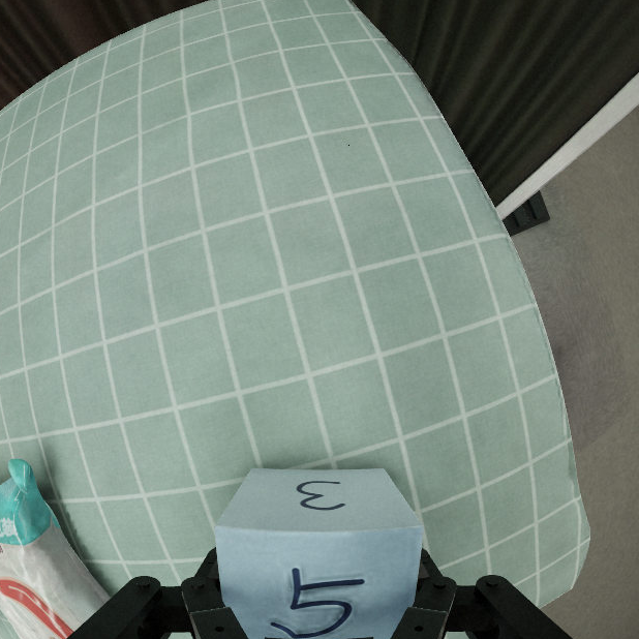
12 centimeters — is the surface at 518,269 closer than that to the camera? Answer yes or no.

No

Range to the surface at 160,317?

18 centimeters

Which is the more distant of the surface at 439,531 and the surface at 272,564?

The surface at 439,531

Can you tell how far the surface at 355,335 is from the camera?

18 centimeters

